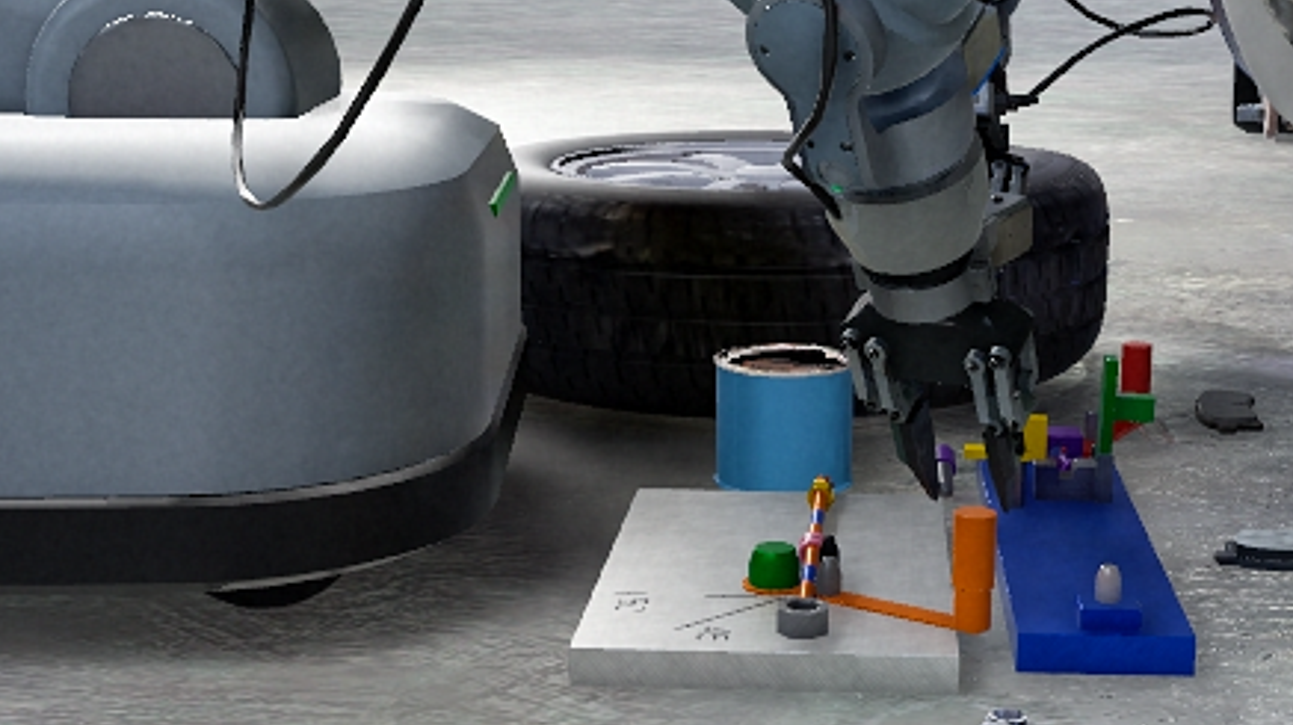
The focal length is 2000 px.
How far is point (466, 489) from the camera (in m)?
1.10
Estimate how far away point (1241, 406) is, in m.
1.63
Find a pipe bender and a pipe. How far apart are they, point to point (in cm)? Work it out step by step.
Pipe bender: pixel (886, 634), depth ≈ 105.2 cm
Pipe: pixel (797, 611), depth ≈ 104.4 cm
Offset across the image ≈ 4.8 cm
Depth offset = 105.2 − 104.4 = 0.8 cm
Total distance = √(offset across the image² + depth offset²) = √(4.8² + 0.8²) = 4.9 cm
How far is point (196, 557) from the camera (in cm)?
100.7
